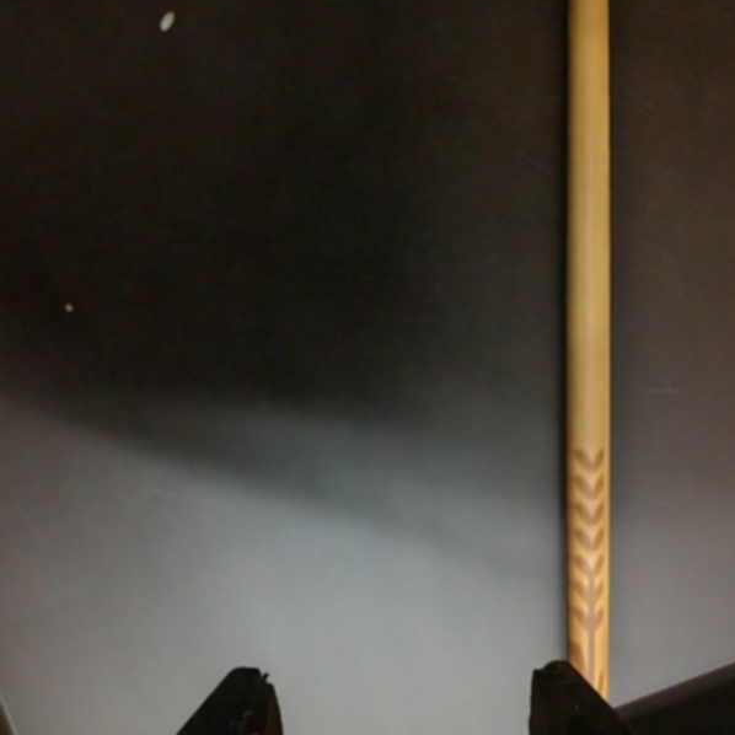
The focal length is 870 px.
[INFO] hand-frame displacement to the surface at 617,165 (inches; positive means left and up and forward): [-1.6, 1.6, 3.9]
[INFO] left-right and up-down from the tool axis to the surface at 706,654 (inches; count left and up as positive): [-2.3, -1.9]
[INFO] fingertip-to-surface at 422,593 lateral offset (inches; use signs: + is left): -0.1
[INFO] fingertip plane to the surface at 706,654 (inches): 2.4
